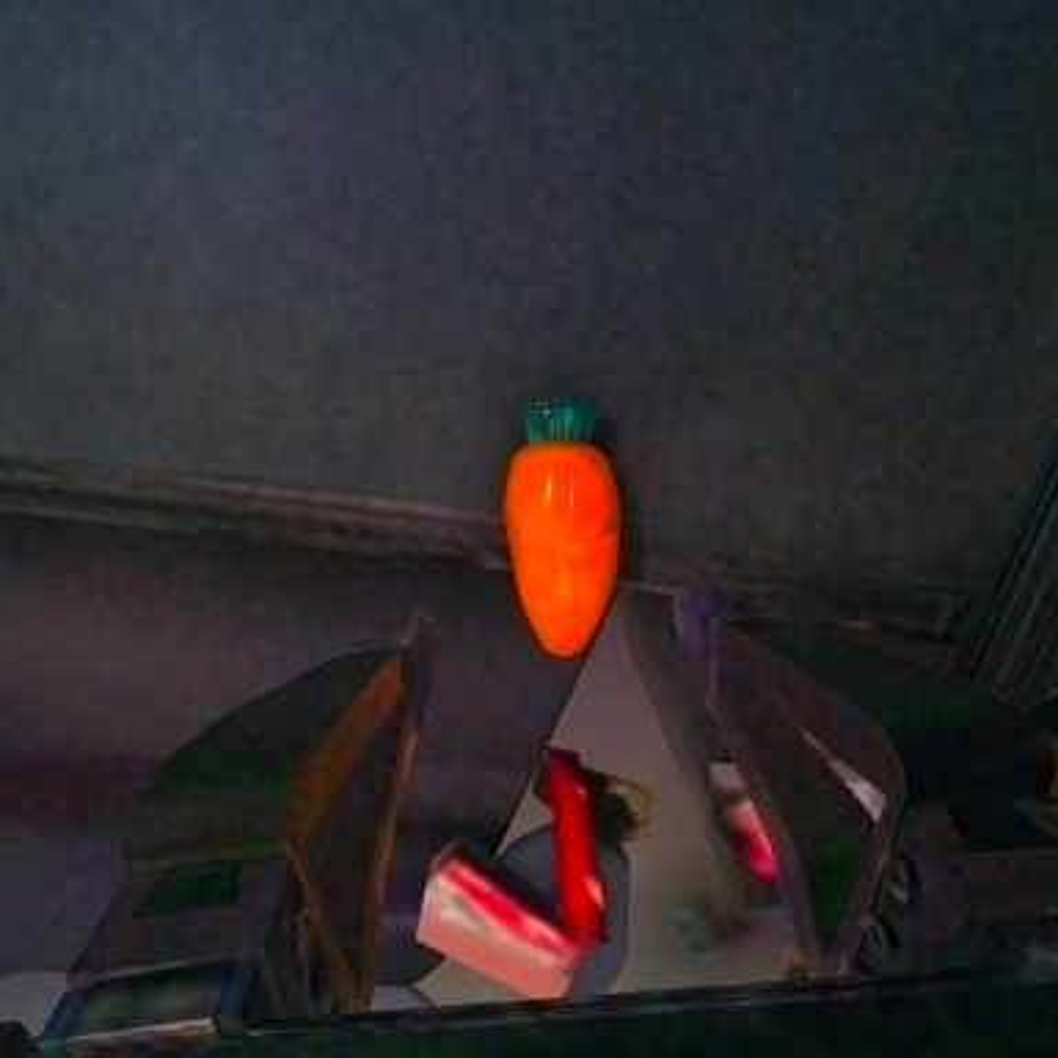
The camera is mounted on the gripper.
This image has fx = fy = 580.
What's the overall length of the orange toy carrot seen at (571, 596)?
8.3 centimeters
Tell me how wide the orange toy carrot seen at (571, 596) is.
3.6 centimeters
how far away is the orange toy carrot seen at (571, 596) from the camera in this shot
18.1 centimeters
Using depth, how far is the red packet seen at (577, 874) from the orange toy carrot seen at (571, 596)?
39.0 centimeters
